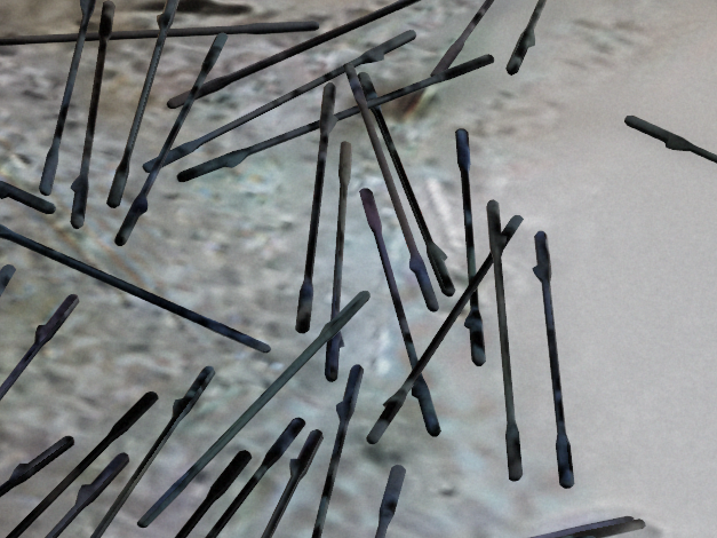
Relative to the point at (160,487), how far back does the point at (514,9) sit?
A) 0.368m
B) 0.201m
B) 0.201m
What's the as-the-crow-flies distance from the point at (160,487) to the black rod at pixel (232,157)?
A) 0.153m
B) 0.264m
A) 0.153m
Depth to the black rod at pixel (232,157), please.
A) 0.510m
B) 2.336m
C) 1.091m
C) 1.091m
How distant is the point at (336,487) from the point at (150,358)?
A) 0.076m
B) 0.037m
A) 0.076m
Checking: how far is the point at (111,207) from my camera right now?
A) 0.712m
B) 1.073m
B) 1.073m
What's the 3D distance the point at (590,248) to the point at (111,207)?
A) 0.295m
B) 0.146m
B) 0.146m
